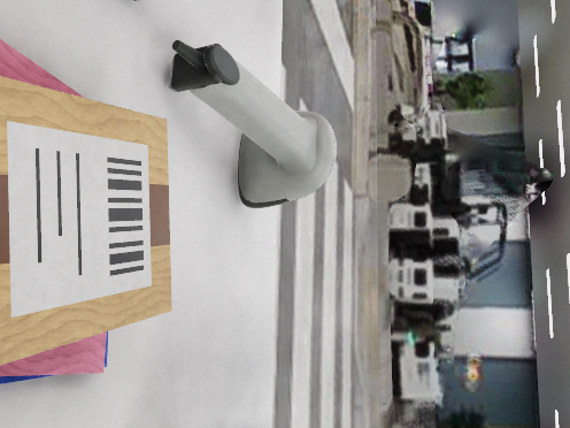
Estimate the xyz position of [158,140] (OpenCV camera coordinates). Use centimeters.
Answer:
(-5.4, -3.1, 29.4)

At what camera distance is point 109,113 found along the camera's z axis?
25.7 centimetres

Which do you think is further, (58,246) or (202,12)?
(202,12)

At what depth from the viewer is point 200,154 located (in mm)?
466

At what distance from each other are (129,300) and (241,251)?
0.929 feet

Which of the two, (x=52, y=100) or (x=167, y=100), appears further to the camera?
(x=167, y=100)

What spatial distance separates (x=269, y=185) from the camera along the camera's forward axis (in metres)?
0.52

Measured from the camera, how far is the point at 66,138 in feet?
0.76

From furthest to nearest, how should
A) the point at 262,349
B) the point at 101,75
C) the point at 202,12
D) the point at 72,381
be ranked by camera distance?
the point at 262,349, the point at 202,12, the point at 101,75, the point at 72,381

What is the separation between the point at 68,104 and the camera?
0.23 metres

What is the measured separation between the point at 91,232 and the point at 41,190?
0.102 feet

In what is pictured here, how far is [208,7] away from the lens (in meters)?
0.49

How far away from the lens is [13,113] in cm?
20.5

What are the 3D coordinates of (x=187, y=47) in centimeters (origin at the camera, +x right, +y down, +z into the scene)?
(-5.4, -9.3, 38.5)

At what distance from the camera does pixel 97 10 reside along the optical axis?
334 mm

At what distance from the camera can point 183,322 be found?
43.0 centimetres

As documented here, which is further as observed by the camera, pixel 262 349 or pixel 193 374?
pixel 262 349

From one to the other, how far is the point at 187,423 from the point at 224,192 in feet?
0.55

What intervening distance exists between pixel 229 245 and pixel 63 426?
23.8cm

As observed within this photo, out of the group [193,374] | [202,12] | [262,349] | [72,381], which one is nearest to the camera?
[72,381]

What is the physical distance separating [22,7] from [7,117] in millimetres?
94

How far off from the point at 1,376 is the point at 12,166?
0.09 metres

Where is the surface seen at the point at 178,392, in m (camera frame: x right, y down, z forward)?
(-0.064, 0.108, 0.420)
